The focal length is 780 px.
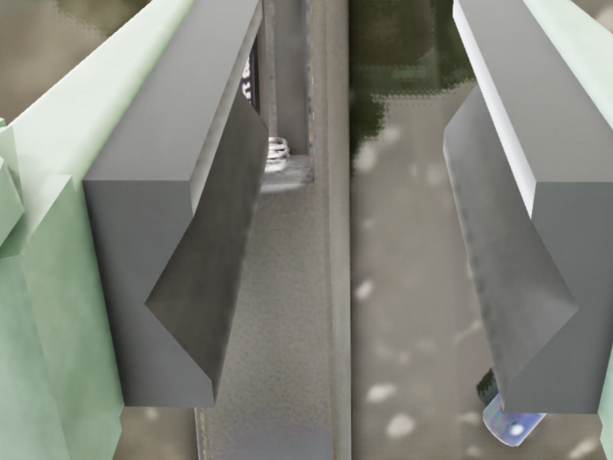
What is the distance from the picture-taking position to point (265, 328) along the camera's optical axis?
16.0cm

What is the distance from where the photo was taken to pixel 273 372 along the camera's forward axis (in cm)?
16.5

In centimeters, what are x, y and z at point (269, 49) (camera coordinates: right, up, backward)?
(-0.7, 3.5, -15.0)

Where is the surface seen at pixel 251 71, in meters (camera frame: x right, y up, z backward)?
(-0.010, 0.029, -0.142)

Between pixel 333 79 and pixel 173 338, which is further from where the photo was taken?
pixel 333 79

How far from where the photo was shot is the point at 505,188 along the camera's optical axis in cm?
7.8

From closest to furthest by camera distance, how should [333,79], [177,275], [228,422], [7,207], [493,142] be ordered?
[7,207] → [177,275] → [493,142] → [333,79] → [228,422]

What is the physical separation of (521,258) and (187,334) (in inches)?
1.17

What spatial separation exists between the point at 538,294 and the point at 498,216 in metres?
0.015

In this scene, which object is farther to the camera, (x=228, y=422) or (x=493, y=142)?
(x=228, y=422)

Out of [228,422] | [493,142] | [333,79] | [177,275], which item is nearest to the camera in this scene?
[177,275]

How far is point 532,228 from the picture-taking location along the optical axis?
0.070m

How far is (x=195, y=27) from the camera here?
84 millimetres

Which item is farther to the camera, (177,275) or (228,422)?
(228,422)

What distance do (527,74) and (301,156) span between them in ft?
0.290

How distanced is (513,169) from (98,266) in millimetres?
32

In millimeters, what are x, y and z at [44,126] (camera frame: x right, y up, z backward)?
(-20, 8, -60)

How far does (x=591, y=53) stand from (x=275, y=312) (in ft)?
0.322

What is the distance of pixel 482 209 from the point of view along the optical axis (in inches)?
3.20

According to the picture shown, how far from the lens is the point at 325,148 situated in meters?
0.144

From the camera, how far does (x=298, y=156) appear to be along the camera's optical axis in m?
0.155

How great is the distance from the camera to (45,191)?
0.050m
